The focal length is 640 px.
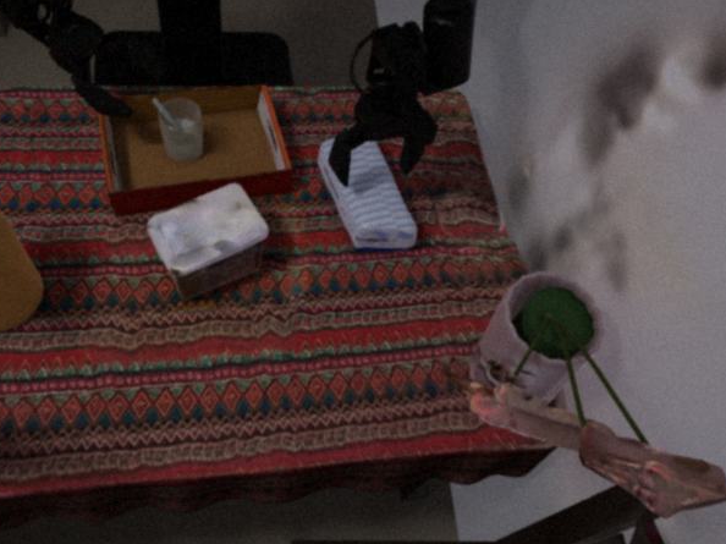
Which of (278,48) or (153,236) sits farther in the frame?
(278,48)

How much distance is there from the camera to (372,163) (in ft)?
3.898

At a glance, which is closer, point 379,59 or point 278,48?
point 379,59

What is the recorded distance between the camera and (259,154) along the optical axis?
1.252 m

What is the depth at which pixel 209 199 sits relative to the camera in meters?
1.046

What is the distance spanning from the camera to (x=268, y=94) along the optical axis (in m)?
1.245

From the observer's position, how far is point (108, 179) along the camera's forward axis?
1.094 metres

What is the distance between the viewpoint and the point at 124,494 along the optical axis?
984 millimetres

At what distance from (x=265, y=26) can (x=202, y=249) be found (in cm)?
176.9

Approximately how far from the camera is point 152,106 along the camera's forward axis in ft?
4.012

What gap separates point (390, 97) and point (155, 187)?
432 mm

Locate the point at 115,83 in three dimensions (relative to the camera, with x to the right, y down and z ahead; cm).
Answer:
(-70.8, -53.9, 182.3)

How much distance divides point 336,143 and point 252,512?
1036 mm

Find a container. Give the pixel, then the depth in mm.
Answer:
(237,260), 1045 mm

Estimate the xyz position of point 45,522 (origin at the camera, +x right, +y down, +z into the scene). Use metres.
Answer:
(-0.767, 0.605, 1.541)

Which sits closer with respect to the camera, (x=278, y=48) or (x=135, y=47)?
(x=135, y=47)

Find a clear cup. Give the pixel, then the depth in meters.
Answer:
(182, 147), 1.168 meters

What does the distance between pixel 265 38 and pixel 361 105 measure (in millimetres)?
1142

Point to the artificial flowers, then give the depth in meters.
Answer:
[606,454], 0.614 meters

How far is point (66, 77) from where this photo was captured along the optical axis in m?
2.221
